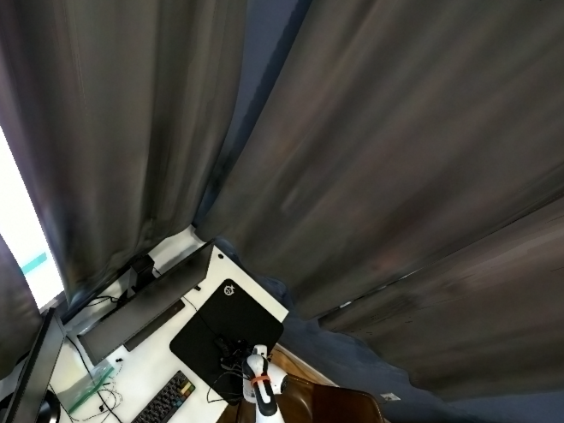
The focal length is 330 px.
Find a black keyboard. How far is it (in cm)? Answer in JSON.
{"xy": [169, 404], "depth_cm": 135.6}
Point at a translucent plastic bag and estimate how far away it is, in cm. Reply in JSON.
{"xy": [86, 387], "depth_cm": 128.7}
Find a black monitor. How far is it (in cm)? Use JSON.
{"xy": [138, 324], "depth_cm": 132.8}
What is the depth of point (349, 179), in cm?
106.9
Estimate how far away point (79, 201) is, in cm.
69.1
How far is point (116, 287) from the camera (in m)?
1.521
